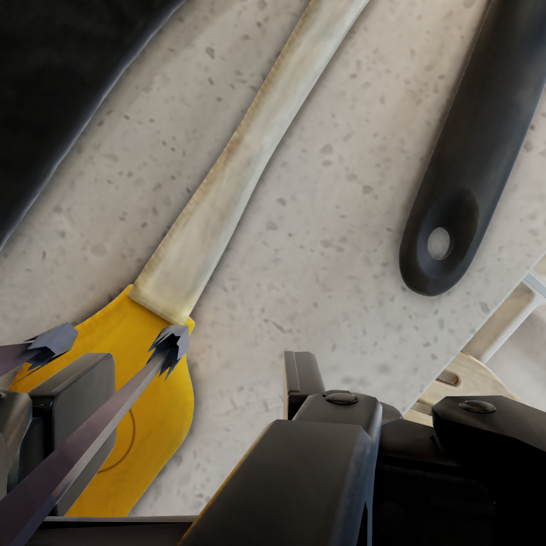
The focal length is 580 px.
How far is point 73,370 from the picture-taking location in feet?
0.368

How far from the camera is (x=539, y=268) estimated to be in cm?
34.9

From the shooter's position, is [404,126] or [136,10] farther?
[404,126]

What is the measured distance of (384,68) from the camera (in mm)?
214

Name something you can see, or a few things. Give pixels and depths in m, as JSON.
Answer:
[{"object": "black turner", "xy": [471, 195], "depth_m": 0.196}]

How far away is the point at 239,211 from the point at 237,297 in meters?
0.036

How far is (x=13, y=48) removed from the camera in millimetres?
169

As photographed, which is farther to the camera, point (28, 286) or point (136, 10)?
point (28, 286)

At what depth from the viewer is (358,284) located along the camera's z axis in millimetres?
221

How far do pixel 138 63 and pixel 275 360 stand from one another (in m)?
0.121

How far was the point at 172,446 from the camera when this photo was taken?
0.215 meters

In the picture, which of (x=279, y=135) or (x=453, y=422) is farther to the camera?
(x=279, y=135)

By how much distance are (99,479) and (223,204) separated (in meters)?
0.111

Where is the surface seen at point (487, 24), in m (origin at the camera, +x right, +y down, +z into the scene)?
(0.074, -0.086, 0.202)

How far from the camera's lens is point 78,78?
6.88 inches

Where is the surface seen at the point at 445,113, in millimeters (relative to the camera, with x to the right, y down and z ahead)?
(64, -59, 216)

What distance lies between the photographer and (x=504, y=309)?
35.0 cm
